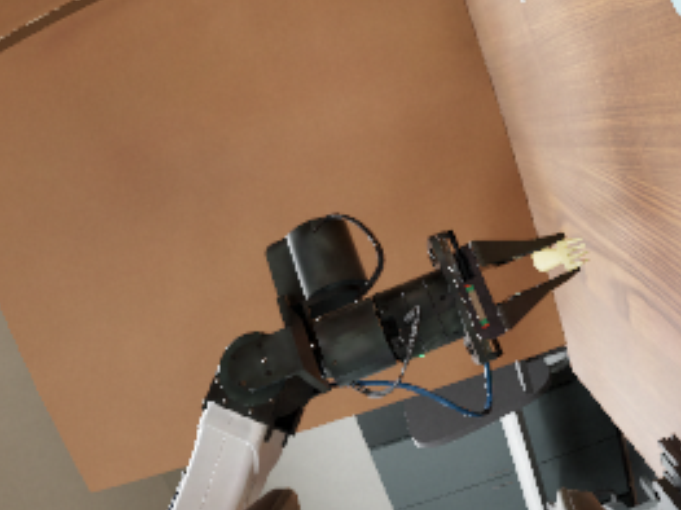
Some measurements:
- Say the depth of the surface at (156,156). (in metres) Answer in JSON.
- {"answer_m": 0.858}
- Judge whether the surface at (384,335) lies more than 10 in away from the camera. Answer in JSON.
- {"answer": true}
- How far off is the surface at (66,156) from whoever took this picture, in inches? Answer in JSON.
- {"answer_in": 33.9}
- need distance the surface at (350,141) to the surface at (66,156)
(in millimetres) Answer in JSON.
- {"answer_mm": 395}
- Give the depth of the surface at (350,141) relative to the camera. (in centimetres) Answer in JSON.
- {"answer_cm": 84.5}
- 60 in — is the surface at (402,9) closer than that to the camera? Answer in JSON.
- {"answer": true}
